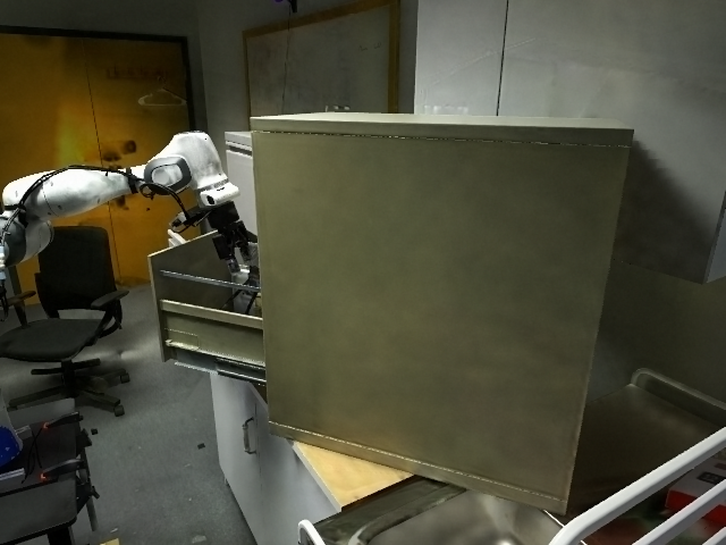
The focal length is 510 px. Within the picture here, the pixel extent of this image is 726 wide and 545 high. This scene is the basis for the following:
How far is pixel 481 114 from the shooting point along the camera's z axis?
57.97 inches

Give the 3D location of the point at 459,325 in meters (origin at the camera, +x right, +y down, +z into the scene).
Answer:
(0.192, 0.105, 1.004)

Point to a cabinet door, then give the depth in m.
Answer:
(230,402), 1.910 m

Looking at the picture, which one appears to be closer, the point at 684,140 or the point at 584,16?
the point at 684,140

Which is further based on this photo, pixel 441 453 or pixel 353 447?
pixel 353 447

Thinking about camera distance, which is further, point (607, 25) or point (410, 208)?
point (607, 25)

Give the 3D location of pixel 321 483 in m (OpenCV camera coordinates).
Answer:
(-0.094, 0.476, 1.145)

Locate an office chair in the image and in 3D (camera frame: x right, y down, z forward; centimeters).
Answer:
(93,261), at (-153.1, -6.1, 287.8)

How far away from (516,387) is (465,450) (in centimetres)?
19.6

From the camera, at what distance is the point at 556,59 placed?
1.24m

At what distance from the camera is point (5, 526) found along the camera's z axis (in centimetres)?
121.6

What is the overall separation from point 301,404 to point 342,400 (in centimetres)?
11.5

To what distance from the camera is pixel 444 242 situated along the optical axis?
964 mm

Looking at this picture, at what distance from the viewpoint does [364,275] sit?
3.443 feet

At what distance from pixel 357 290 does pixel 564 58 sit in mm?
760

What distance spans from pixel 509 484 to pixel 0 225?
49.01 inches

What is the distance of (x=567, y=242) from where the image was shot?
0.88m

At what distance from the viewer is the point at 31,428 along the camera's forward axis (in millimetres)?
1550

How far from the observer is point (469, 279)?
0.97m
